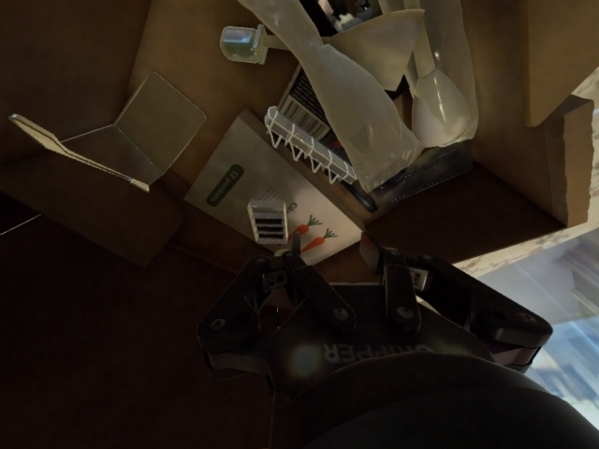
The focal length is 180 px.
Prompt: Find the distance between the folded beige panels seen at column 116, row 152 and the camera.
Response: 16.6 cm

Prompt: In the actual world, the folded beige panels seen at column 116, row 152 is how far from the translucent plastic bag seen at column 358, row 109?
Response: 21.0 cm

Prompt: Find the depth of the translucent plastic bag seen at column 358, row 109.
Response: 10.2 cm

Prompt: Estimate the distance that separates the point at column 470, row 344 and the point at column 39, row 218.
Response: 32.8 cm

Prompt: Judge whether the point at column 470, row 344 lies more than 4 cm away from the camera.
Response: Yes

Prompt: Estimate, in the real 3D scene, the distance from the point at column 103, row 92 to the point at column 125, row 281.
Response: 16.3 cm

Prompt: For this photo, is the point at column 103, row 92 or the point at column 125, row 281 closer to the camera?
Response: The point at column 103, row 92

